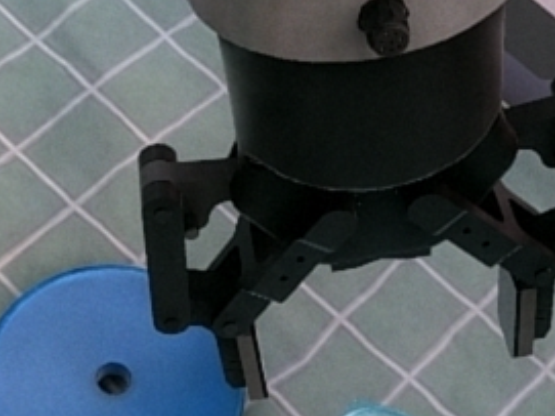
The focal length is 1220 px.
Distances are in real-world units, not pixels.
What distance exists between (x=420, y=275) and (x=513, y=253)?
17.0 cm

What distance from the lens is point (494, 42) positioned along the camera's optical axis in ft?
1.035

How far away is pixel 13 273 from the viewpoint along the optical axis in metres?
0.517

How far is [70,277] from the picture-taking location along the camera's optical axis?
0.509 metres

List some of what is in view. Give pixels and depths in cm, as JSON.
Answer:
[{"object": "blue round disc", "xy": [21, 400], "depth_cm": 47.6}]

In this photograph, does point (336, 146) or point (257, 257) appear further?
point (257, 257)

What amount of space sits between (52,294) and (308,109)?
0.228m

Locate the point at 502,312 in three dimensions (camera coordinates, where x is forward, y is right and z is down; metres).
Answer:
(0.427, 0.078, 0.036)

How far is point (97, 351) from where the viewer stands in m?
0.493

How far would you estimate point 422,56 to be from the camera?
297mm

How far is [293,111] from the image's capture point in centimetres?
31.0

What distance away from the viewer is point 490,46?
1.029 feet

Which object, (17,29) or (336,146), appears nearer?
(336,146)

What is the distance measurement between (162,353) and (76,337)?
36mm

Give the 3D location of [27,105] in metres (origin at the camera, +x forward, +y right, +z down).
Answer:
(0.561, -0.115, -0.047)

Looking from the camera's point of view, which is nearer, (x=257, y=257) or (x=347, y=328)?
(x=257, y=257)

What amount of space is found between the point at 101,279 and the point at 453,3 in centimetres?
26.6

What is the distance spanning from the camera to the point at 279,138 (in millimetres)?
320
